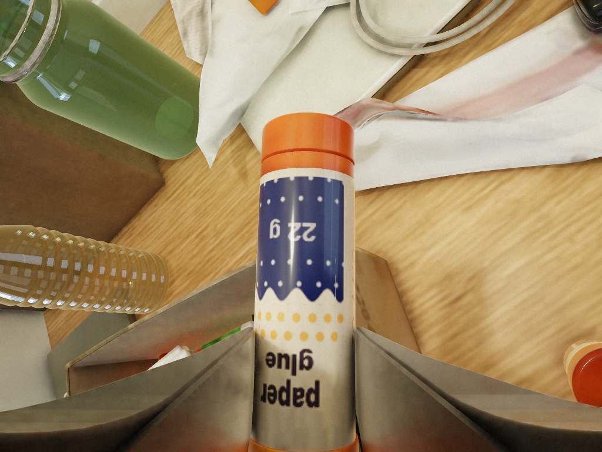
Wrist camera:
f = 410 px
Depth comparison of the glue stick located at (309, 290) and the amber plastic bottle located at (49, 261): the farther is the amber plastic bottle.
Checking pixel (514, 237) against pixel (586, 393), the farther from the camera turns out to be pixel (514, 237).
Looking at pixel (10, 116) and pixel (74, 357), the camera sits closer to pixel (10, 116).
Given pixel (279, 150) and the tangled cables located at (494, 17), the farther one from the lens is the tangled cables located at (494, 17).
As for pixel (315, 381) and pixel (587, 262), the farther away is pixel (587, 262).
